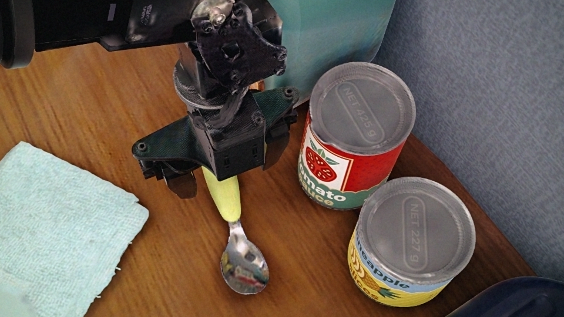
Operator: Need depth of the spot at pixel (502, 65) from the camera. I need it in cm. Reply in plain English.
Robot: It's roughly 34.0 cm from the lens.
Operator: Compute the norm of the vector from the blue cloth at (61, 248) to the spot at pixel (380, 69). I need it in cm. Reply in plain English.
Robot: Just about 23.7 cm.
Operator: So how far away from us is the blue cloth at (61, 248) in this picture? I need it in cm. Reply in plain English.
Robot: It's roughly 38.6 cm from the lens.
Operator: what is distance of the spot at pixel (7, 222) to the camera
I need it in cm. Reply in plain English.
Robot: I'd say 39.3 cm.
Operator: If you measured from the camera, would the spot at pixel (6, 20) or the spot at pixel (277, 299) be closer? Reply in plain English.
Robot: The spot at pixel (6, 20) is nearer the lens.
